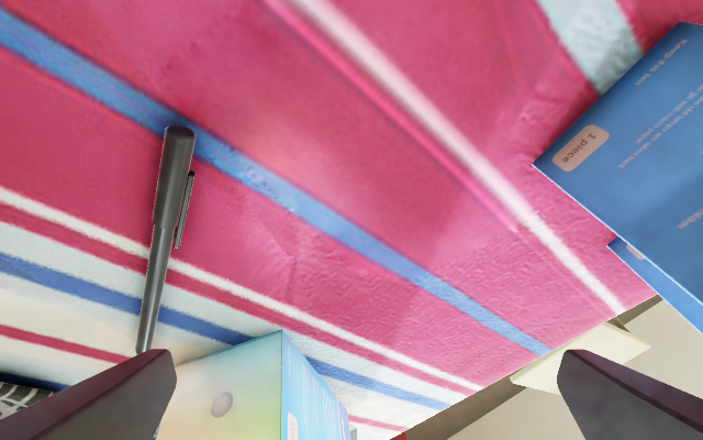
What's the along-axis gap between the gripper tips and the dark grey pen at (167, 218)? Report lengths in centimetres. Answer: 5.8 centimetres
What's the along-axis gap between the gripper tips and the spot at pixel (283, 256)? Report lengths in centimetres. Answer: 8.2 centimetres
What's the along-axis gap between the gripper tips and the spot at pixel (701, 268)? Report lengths in centimetres. Answer: 2.1 centimetres
What's the along-axis gap between the gripper tips and the spot at pixel (261, 233)? Report lengths in centimetres. Answer: 7.6 centimetres
Work out how much the end effector should move sideways and vertically to point at the dark grey pen at (167, 218). Report lengths in centimetres. Answer: left: 7.1 centimetres, up: 1.1 centimetres
